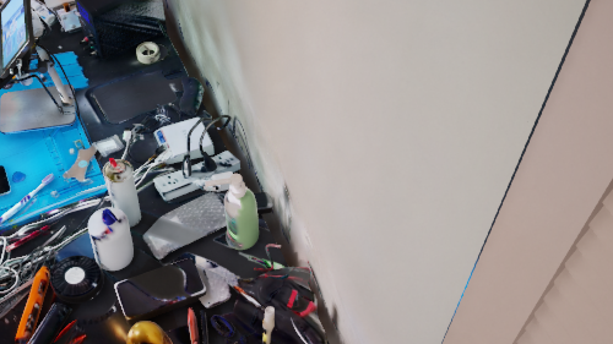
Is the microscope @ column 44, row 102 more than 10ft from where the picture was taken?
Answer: Nope
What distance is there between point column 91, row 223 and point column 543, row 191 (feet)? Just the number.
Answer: 3.3
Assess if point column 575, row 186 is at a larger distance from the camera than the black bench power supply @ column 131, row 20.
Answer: Nope
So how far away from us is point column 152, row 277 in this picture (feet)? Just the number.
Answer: 5.0
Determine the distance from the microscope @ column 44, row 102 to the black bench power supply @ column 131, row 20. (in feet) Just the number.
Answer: 0.9
